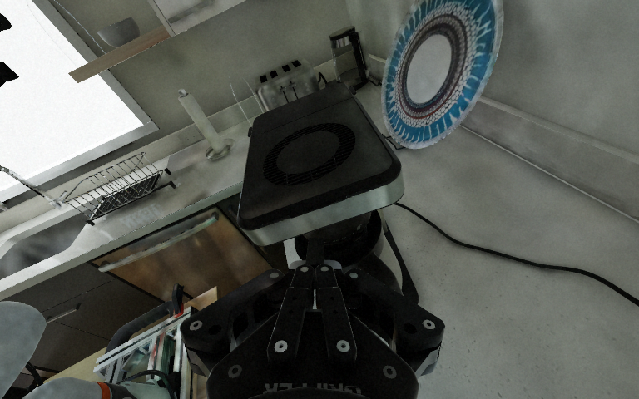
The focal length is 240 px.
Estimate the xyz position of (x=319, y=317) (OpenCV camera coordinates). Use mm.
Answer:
(0, 59, 122)

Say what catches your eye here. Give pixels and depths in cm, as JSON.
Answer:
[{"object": "coffee maker", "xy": [340, 181], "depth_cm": 22.5}, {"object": "glass kettle jug", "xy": [352, 70], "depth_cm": 113.9}, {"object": "dish rack", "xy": [121, 198], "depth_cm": 117.4}, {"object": "paper towel roll", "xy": [220, 148], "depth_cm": 122.2}, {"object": "blue patterned round plate", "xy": [463, 53], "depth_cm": 57.1}, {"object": "power cord", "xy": [418, 215], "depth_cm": 53.0}]

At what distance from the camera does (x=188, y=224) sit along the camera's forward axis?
1.04 m

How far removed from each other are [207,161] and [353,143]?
3.714 ft

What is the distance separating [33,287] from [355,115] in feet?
5.03

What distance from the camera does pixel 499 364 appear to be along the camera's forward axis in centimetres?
35.6

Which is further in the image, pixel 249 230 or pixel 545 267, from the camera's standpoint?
pixel 545 267

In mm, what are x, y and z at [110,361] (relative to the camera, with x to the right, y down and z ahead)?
(-582, 450, 675)

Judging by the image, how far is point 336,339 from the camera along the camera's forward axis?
0.336 ft

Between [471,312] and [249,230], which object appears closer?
[249,230]

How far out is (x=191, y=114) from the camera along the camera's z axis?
1.08m

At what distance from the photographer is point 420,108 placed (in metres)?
0.71

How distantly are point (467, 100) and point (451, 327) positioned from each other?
1.605ft

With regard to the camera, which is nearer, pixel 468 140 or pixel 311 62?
pixel 468 140

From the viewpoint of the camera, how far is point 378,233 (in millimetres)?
327

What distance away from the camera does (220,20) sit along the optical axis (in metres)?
1.17

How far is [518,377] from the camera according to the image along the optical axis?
1.115ft

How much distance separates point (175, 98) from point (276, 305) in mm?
1519
